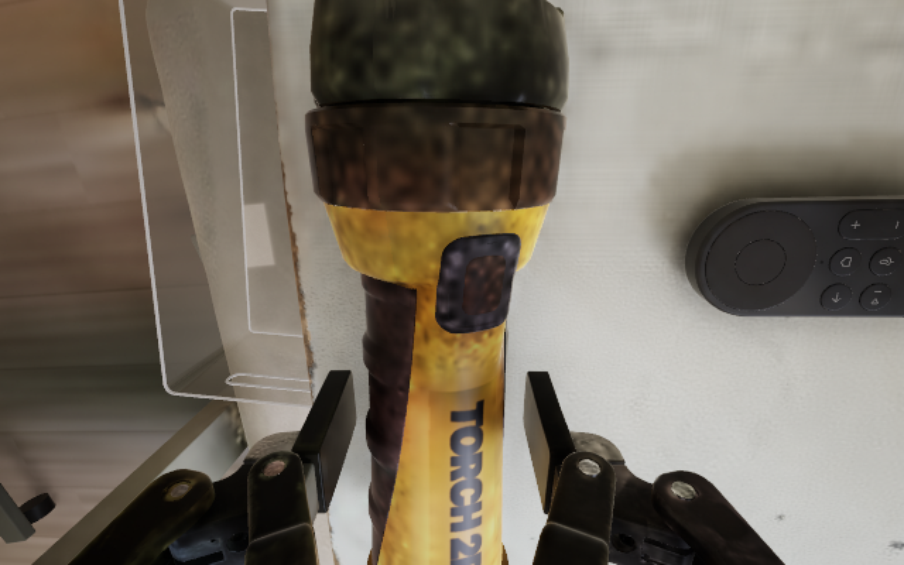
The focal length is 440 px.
The estimated depth of the black remote from the camera is 13.8 centimeters.
In image space, the end effector points at the black remote after moving up.
The side of the gripper that the black remote is on is the right.
The axial distance from the jaws to pixel (754,411) is 1.4 centimeters.
Comparing distances from the fingertips to pixel (781,129) and to pixel (338,355), the shorter one belongs to pixel (338,355).
